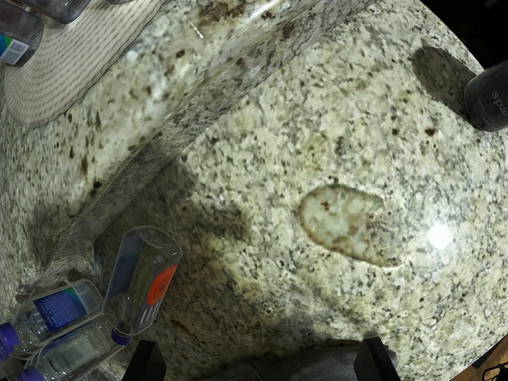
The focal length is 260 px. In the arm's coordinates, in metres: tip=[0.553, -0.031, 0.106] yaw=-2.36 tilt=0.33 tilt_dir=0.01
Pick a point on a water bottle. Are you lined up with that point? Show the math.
Water bottle: pixel (138, 304)
Where the gripper would land: (293, 252)
Gap right in the image ≈ -0.160 m
Gap up in the image ≈ -0.060 m
Image right, in the arm's axes = (cos(yaw), sin(yaw)) = (cos(-2.36), sin(-2.36)) = (-0.710, -0.704)
Image up, in the arm's axes = (-sin(yaw), cos(yaw)) = (0.704, -0.710)
Move = gap right · image right + gap up · image up = -0.160 · (-0.710, -0.704) + (-0.060) · (0.704, -0.710) = (0.071, 0.155) m
Target = tip + move = (0.553, -0.031) + (0.071, 0.155) = (0.624, 0.124) m
Length of the move = √(0.071² + 0.155²) = 0.170 m
Lined up (within 0.02 m)? 0.170 ≥ 0.02, so no
